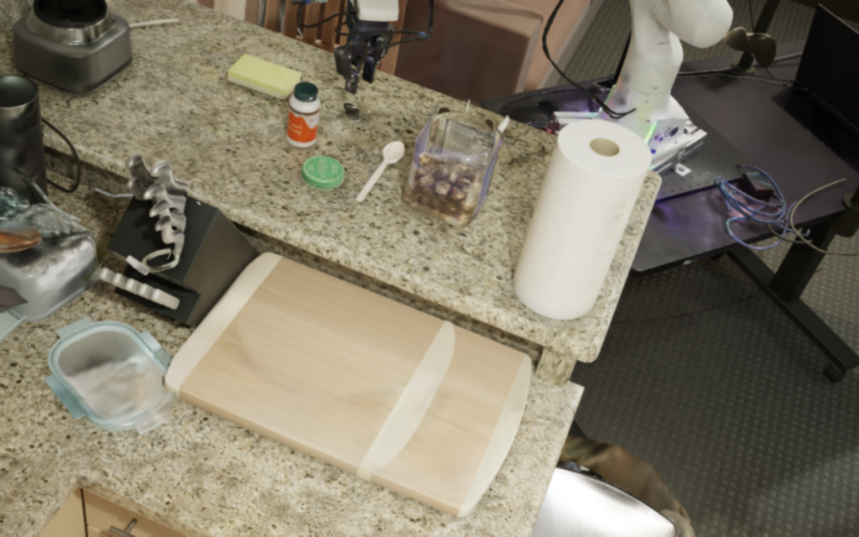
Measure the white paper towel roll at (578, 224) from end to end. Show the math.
Physical size ≈ 30.7 cm
Edges: (548, 317), (613, 122)
Size in the image = sqrt((613 - 548)^2 + (317 - 122)^2) = 206 px
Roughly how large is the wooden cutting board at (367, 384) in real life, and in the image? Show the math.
Physical size ≈ 49.8 cm
Edges: (205, 316), (511, 444)
Size in the image = sqrt((511 - 205)^2 + (444 - 316)^2) = 332 px
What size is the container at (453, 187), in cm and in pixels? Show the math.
Physical size ≈ 19.9 cm
Edges: (437, 219), (469, 99)
Size in the image = sqrt((469 - 437)^2 + (219 - 99)^2) = 124 px
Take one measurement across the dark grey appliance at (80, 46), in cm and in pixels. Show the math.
Physical size ≈ 19.3 cm
Edges: (13, 46), (131, 46)
Size in the image = 131 - 13 = 118 px
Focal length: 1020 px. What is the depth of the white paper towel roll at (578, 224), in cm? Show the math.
Distance from the camera = focal length * physical size / size in the image = 1020 * 30.7 / 206 = 152.0 cm
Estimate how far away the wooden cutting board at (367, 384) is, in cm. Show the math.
Distance from the camera = focal length * physical size / size in the image = 1020 * 49.8 / 332 = 153.0 cm
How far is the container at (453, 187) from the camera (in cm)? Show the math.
Distance from the camera = focal length * physical size / size in the image = 1020 * 19.9 / 124 = 163.7 cm
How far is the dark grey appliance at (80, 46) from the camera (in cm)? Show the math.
Distance from the camera = focal length * physical size / size in the image = 1020 * 19.3 / 118 = 166.8 cm
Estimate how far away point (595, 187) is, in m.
1.373
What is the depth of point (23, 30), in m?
1.711
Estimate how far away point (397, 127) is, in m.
1.835
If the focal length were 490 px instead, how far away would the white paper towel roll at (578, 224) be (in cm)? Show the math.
Distance from the camera = focal length * physical size / size in the image = 490 * 30.7 / 206 = 73.0 cm
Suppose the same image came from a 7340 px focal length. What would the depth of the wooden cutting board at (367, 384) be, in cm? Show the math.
Distance from the camera = focal length * physical size / size in the image = 7340 * 49.8 / 332 = 1101.0 cm
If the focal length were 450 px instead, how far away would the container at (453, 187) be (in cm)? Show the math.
Distance from the camera = focal length * physical size / size in the image = 450 * 19.9 / 124 = 72.2 cm
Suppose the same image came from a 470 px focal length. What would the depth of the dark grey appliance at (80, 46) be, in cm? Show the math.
Distance from the camera = focal length * physical size / size in the image = 470 * 19.3 / 118 = 76.9 cm
